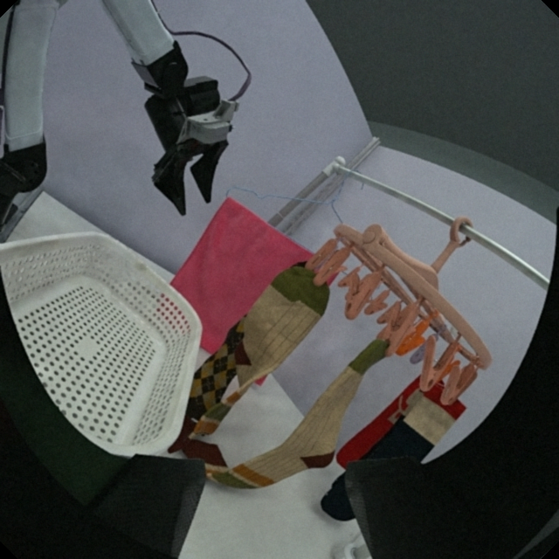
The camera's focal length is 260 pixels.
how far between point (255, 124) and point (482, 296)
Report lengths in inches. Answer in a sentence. It comes to 31.7 inches.
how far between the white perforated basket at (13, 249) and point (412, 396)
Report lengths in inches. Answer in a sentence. It comes to 23.4 inches.
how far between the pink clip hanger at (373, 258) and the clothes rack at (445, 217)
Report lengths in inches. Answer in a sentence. It comes to 6.3 inches.
